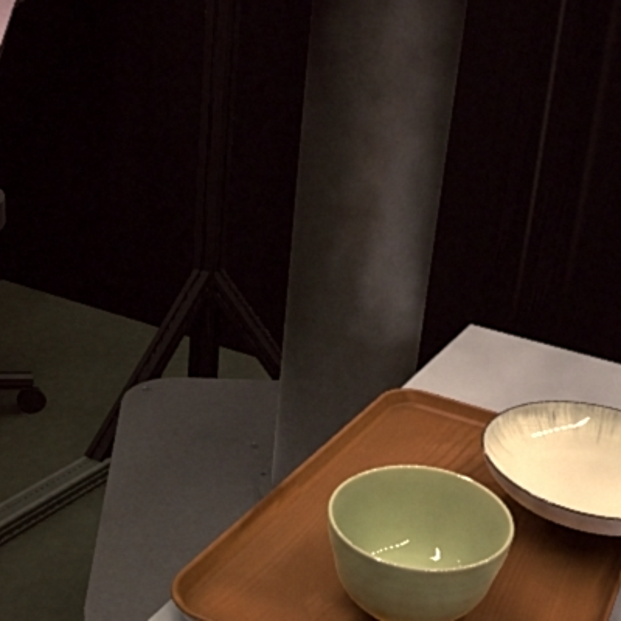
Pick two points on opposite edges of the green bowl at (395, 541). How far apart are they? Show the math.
Real span: about 11.6 cm
Edge pixels: (330, 543), (510, 543)
Span in pixels = 510 - 330 = 180 px
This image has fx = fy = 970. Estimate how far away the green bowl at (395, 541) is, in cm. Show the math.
Distance = focal length * real span / span in pixels = 970 * 11.6 / 180 = 62.5 cm
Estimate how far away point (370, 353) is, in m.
1.056
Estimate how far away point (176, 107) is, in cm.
241.7
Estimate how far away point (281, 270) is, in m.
2.424
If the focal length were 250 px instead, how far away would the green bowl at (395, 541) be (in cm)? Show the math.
Distance = focal length * real span / span in pixels = 250 * 11.6 / 180 = 16.1 cm
